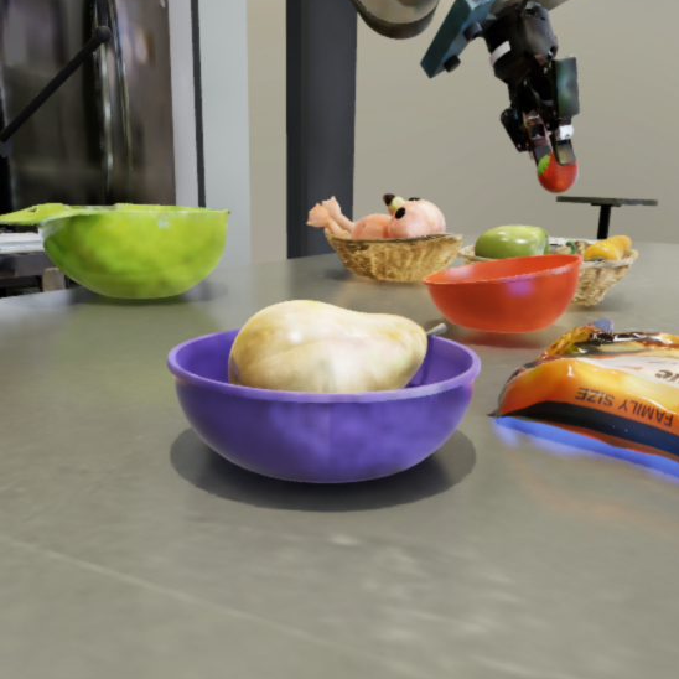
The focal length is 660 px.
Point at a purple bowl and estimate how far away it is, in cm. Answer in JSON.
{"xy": [278, 445], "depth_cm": 24.6}
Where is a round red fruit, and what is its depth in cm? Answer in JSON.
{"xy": [551, 175], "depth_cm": 73.9}
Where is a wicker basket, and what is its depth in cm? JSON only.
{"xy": [387, 252], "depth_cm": 85.1}
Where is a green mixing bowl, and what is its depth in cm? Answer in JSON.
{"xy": [97, 234], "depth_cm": 60.8}
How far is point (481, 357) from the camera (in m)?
0.501
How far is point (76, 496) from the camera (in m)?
0.253
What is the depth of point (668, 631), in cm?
18.8
